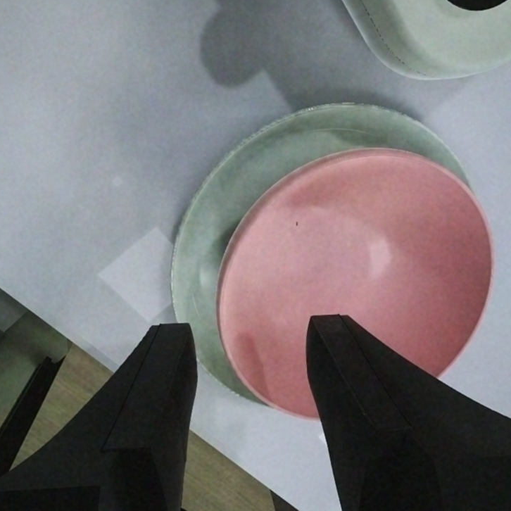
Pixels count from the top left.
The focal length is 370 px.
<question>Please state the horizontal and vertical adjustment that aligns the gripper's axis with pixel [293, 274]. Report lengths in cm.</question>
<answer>2.9 centimetres to the right / 1.6 centimetres down</answer>
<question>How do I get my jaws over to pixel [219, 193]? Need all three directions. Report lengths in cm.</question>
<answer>1.2 centimetres to the left / 3.0 centimetres up / 9.1 centimetres forward</answer>
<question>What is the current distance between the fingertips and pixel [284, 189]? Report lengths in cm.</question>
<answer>Approximately 5.9 centimetres</answer>
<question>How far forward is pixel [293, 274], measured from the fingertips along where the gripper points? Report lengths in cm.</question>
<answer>Approximately 8.6 centimetres</answer>
